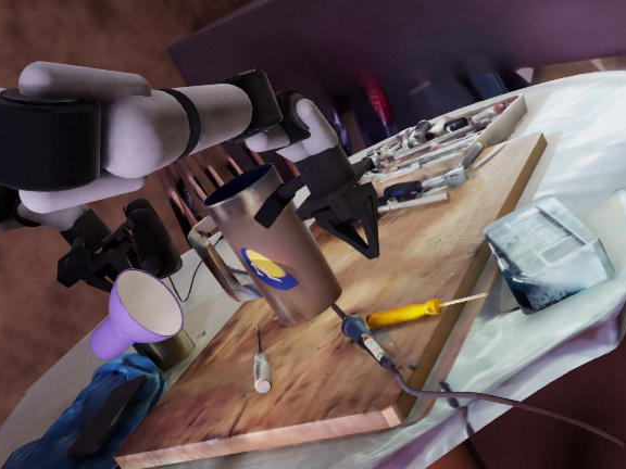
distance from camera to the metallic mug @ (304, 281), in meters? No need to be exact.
1.3 m
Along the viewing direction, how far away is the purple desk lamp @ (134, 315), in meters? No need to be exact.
1.3 m
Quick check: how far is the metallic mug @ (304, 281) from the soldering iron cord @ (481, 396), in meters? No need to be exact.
0.4 m
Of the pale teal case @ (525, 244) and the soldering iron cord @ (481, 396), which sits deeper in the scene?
the pale teal case
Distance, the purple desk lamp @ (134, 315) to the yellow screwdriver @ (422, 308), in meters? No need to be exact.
0.4 m
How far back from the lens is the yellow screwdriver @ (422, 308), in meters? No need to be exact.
1.1 m
